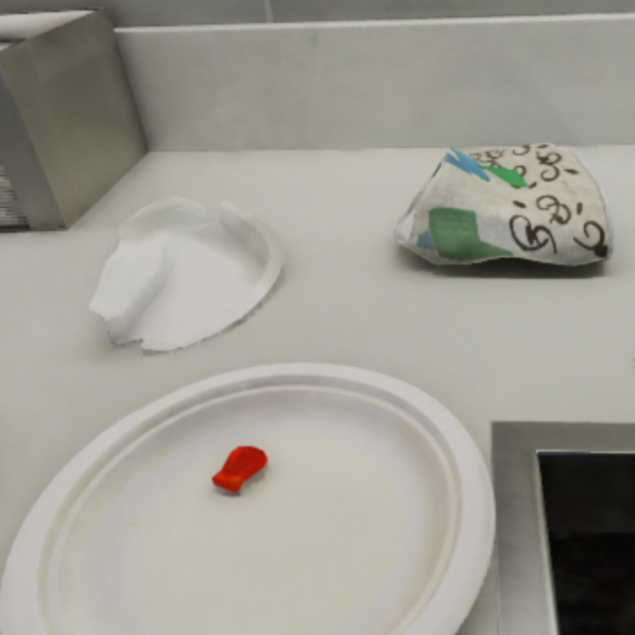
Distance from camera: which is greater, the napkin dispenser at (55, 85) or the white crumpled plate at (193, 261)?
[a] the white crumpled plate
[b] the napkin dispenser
[b] the napkin dispenser
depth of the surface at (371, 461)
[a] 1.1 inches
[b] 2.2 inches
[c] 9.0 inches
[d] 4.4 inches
[c] 9.0 inches
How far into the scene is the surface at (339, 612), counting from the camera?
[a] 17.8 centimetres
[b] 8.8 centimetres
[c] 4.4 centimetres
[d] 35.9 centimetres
[a] 17.8 centimetres
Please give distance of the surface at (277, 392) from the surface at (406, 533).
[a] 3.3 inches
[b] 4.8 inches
[a] 3.3 inches
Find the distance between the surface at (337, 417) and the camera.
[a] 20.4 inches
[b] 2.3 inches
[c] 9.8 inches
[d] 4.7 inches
[c] 9.8 inches
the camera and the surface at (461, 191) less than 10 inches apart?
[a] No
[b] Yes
[a] No
